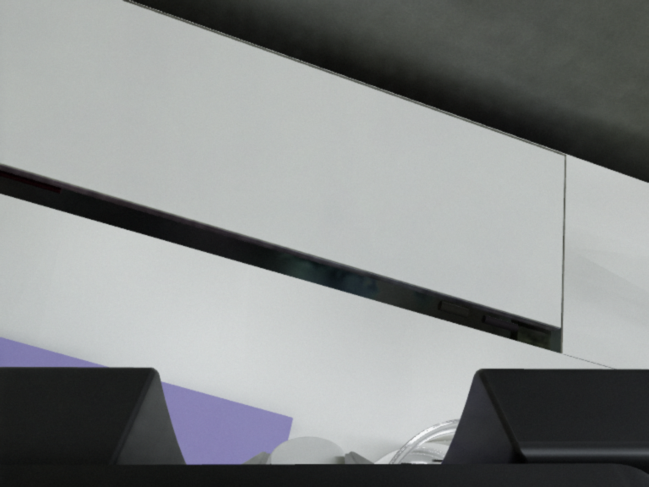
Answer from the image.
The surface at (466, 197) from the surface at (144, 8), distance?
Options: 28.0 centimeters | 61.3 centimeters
28.0 centimeters
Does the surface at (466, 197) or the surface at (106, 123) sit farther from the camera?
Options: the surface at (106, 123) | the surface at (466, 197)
the surface at (466, 197)
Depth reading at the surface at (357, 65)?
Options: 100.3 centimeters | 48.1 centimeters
48.1 centimeters
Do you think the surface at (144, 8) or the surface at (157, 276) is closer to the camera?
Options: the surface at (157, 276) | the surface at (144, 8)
the surface at (157, 276)
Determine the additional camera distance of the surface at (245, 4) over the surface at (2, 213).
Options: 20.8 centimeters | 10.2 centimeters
10.2 centimeters
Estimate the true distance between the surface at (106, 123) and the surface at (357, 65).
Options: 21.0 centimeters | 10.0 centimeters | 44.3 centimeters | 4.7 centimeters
21.0 centimeters
